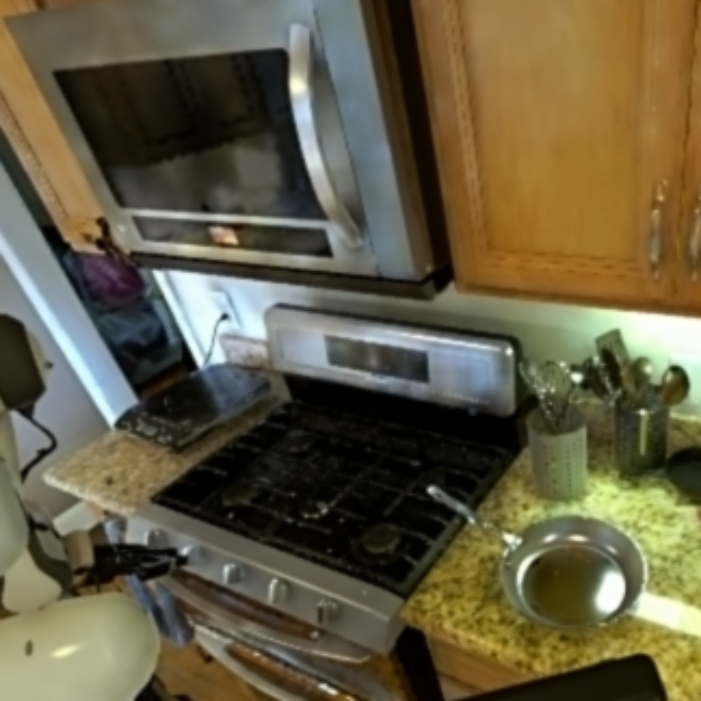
Query: is the point at column 466, row 104 closer than 63 cm to the camera
(yes/no)
Result: no
Query: is the microwave door at column 219, row 141 closer than 200 cm to the camera
(yes/no)
Result: yes
Query: is the metal utensil holder at column 576, row 438 closer than 160 cm to the camera
(yes/no)
Result: yes
Query: is the point at column 531, row 323 closer than 200 cm to the camera
(yes/no)
Result: yes
